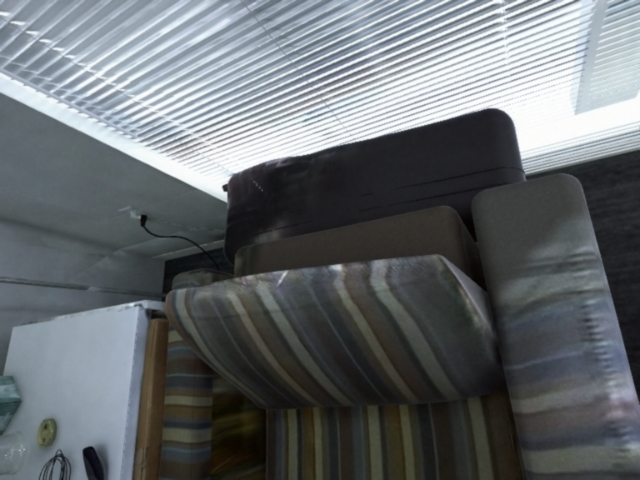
The range from the camera to the surface at (324, 364) is 25.7 inches.
The range from the camera to the black spoon at (91, 464) is 31.4 inches.
The range from the camera to the surface at (623, 188) is 40.7 inches.
The range from the camera to the surface at (372, 471) is 29.6 inches.
